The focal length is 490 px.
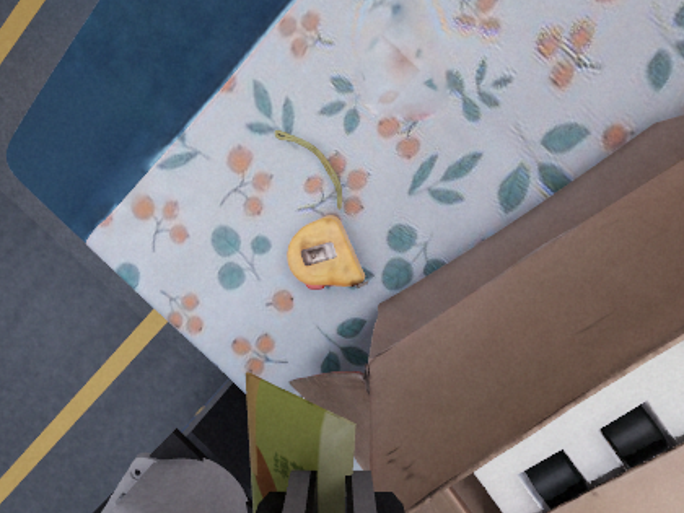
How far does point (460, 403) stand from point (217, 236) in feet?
1.232

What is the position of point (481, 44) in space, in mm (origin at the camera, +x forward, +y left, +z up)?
(475, -134, 203)

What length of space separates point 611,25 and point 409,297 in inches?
12.37

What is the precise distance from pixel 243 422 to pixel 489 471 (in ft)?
1.300

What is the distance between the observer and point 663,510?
345mm

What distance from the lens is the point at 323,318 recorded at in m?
0.537

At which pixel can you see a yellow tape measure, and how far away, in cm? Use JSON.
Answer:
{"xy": [331, 261], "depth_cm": 49.1}

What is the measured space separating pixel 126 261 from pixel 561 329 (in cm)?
47.9

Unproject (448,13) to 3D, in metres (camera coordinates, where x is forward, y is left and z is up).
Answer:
(0.475, -0.103, 0.233)

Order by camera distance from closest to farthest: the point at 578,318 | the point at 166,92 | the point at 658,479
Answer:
the point at 578,318
the point at 658,479
the point at 166,92

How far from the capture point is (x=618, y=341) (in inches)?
7.45

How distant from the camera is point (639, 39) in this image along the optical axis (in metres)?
0.458

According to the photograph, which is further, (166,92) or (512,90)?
(166,92)

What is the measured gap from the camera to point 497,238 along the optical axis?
466 millimetres

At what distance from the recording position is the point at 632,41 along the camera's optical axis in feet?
1.507

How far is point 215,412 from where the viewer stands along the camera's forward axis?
643 millimetres

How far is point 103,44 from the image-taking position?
1.722ft

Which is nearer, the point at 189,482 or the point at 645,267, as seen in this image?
the point at 645,267
